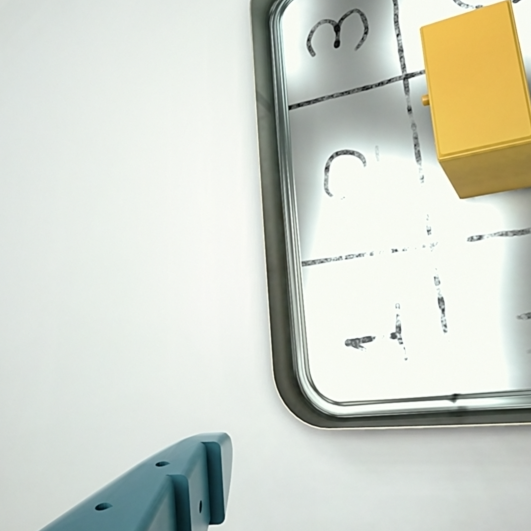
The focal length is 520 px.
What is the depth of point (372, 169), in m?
0.181
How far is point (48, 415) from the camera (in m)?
0.222
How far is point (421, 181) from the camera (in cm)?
17.3
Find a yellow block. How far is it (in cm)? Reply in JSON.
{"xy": [473, 58], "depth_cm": 13.2}
